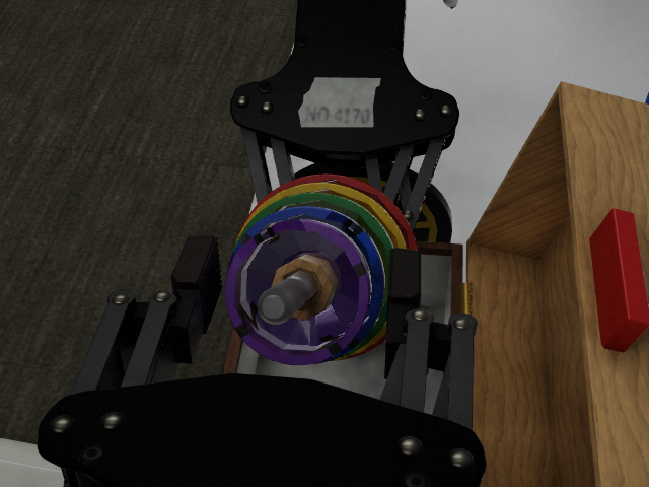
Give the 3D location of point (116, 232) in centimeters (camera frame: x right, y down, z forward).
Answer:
(-38.7, -2.0, 161.8)

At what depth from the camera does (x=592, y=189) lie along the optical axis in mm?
304

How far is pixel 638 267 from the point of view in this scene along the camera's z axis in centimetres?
26.3

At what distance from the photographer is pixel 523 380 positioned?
1.221 ft

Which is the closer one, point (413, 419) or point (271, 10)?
point (413, 419)

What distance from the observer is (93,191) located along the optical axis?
1.689 meters

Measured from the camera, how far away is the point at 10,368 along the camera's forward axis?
143.5 centimetres

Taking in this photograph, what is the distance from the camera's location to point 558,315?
37.9 centimetres

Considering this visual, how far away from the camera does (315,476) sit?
0.168 metres

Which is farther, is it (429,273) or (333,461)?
(429,273)

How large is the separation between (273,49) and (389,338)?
5.944 feet

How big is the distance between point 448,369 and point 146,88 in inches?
69.62

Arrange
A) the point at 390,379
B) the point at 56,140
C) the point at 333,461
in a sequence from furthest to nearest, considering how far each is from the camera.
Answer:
the point at 56,140, the point at 390,379, the point at 333,461

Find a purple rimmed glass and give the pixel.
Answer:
(318,337)

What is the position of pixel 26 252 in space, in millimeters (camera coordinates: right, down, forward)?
(-545, 16, 1595)

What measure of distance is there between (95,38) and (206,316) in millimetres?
1903

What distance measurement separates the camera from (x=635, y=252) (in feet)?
0.874

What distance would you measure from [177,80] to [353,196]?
1.678m
